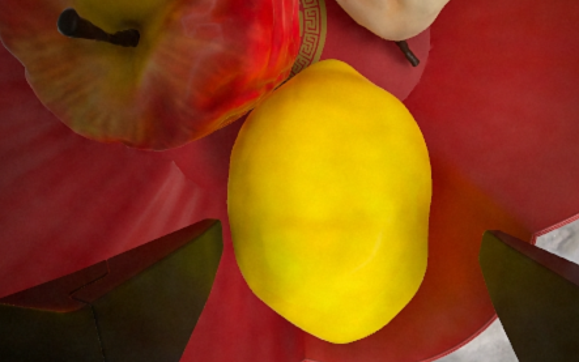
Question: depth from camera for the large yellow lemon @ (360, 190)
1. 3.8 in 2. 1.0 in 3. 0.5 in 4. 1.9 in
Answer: 1

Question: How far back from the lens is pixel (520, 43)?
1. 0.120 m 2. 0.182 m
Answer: 1

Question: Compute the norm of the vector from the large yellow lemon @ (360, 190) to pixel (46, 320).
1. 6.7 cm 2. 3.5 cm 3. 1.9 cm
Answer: 1

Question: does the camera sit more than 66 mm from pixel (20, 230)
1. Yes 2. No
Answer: 1

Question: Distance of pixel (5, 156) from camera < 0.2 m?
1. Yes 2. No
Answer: 1

